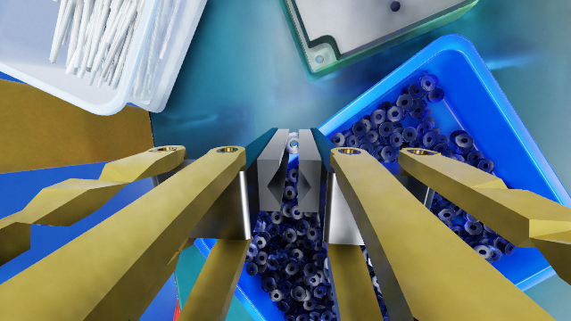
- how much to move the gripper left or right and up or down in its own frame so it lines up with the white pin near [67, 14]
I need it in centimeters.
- The gripper should go 19.9 centimeters left and 9.9 centimeters up.
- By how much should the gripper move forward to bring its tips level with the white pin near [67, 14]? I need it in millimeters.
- About 55 millimeters, forward only.
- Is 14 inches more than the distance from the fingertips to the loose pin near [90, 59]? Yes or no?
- yes
